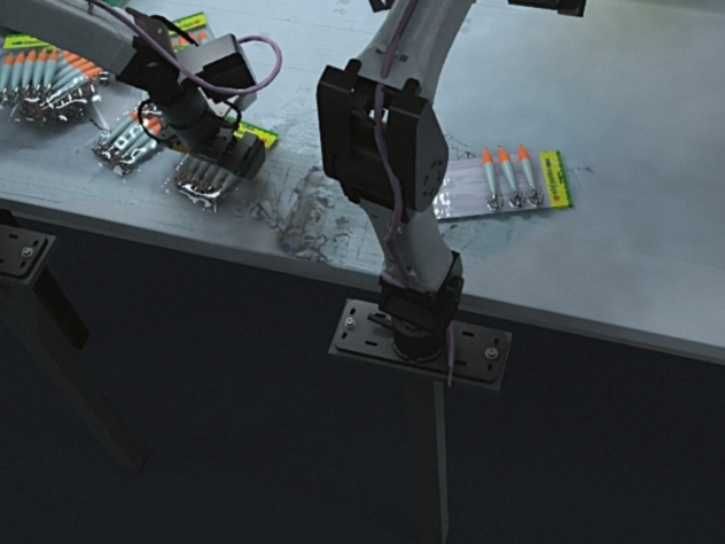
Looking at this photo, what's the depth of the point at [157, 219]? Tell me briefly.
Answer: Somewhere near 1.30 m.
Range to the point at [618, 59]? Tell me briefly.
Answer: Roughly 1.39 m.
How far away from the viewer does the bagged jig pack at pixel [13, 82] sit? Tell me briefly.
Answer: 1.36 m, roughly.
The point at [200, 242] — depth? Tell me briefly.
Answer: 1.27 m, roughly.
